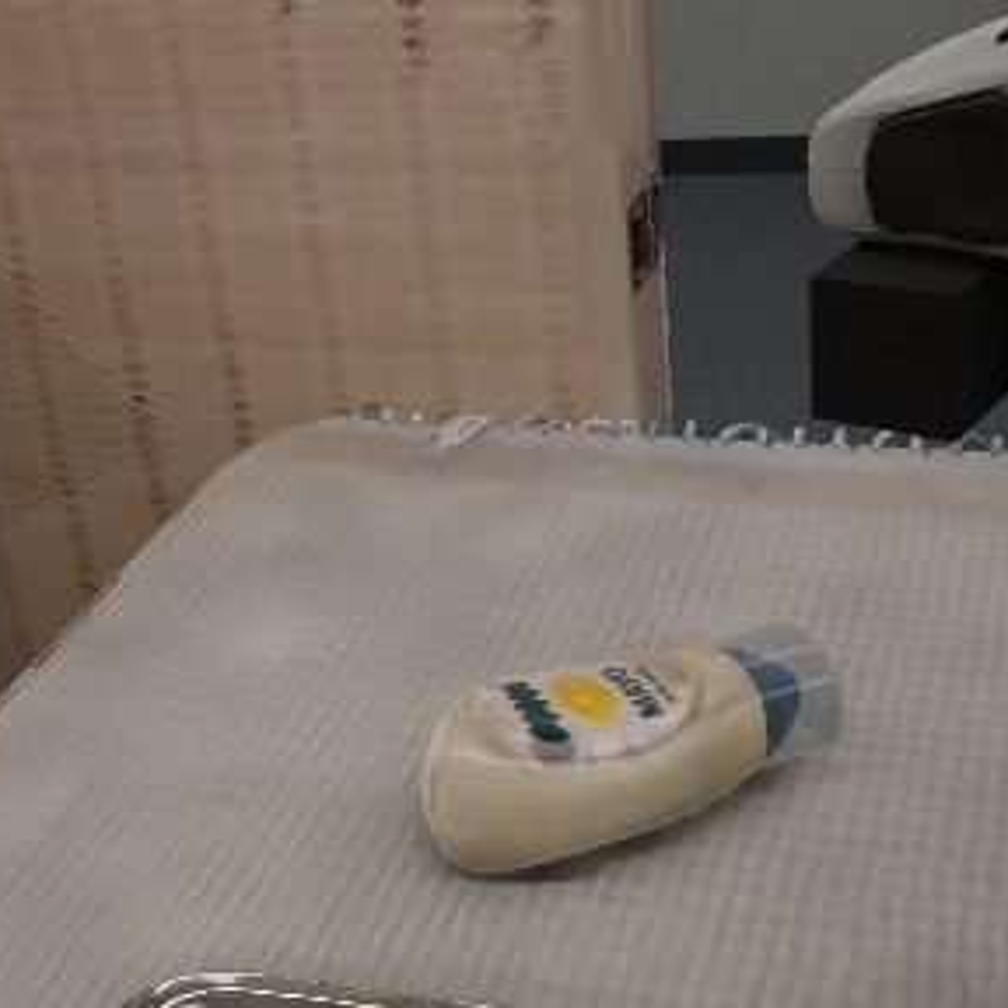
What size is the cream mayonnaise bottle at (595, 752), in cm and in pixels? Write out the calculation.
Physical size ≈ 12.1 cm
Opposite edges: (423, 796), (762, 711)
Size in the image = √((762 - 423)² + (796 - 711)²) = 349 px
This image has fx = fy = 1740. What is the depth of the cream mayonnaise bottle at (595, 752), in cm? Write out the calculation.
Distance from the camera = focal length × physical size / size in the image = 1740 × 12.1 / 349 = 60.3 cm
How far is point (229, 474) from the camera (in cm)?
91.2
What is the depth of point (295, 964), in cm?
56.1
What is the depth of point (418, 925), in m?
0.572
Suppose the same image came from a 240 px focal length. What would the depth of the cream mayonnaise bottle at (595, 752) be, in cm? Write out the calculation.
Distance from the camera = focal length × physical size / size in the image = 240 × 12.1 / 349 = 8.3 cm
